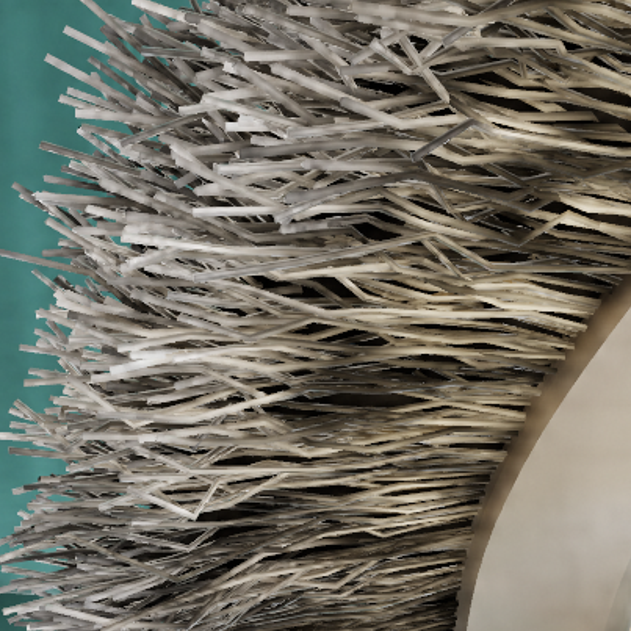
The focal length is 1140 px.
[request] Distance of the red handled wire brush seen at column 540, row 162 from the lens?
(A) 3.8 cm
(B) 6.0 cm
[reply] B
[request] I'm trying to figure out how much farther back the point at column 331, row 332 is than the point at column 367, row 5. Any idea in cm?
[reply] 2.2 cm
[request] How far is the point at column 50, row 129 from where the picture was taken?
(A) 33.5 cm
(B) 18.1 cm
[reply] B
[request] From the camera's point of view, is the point at column 530, row 561 or the point at column 22, row 94 farther away?
(A) the point at column 530, row 561
(B) the point at column 22, row 94
[reply] B
[request] Measured from the camera, is the point at column 21, row 612 farther than the point at column 46, row 365?
(A) Yes
(B) No
[reply] B
